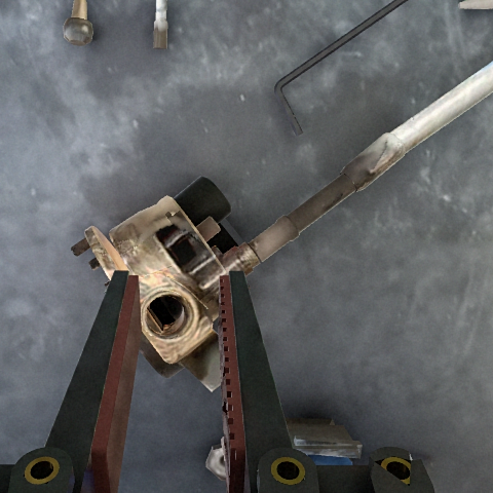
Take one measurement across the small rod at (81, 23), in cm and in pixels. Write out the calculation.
Actual span ≈ 1.1 cm
Opposite edges: (64, 23), (91, 23)
Span in pixels = 91 - 64 = 27 px
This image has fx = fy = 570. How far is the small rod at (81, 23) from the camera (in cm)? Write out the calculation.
Depth = focal length * actual span / span in pixels = 570 * 1.1 / 27 = 23.2 cm
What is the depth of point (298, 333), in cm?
27.0
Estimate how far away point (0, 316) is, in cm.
26.8
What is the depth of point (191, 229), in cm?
21.3
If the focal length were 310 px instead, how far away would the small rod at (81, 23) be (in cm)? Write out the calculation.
Depth = focal length * actual span / span in pixels = 310 * 1.1 / 27 = 12.6 cm
